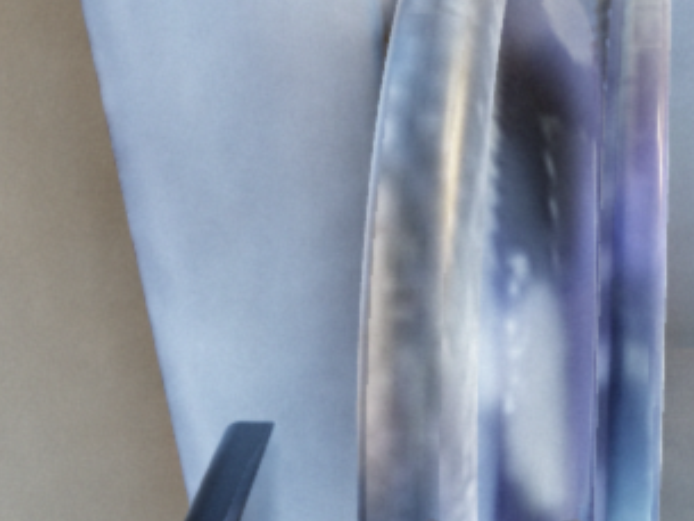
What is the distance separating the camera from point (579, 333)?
0.191m

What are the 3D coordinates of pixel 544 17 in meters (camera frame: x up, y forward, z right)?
(0.034, 0.200, 0.028)

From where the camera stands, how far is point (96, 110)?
0.321 meters

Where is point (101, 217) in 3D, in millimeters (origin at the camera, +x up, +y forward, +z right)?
(10, 336, -56)

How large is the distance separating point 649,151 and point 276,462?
75 mm

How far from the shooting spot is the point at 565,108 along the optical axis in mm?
194

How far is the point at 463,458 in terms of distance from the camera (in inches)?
6.43

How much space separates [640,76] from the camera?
21.9 centimetres

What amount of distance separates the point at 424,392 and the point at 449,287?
1.2cm

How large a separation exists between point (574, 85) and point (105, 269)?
172 millimetres

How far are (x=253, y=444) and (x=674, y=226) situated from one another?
0.752 m

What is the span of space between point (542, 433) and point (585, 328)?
0.068 ft

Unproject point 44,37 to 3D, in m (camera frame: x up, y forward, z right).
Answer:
(0.047, 0.314, -0.064)

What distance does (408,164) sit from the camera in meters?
0.166

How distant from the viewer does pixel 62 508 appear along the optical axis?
0.389 metres

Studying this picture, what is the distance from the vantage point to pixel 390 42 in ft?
0.594

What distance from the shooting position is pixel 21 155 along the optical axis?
331 mm
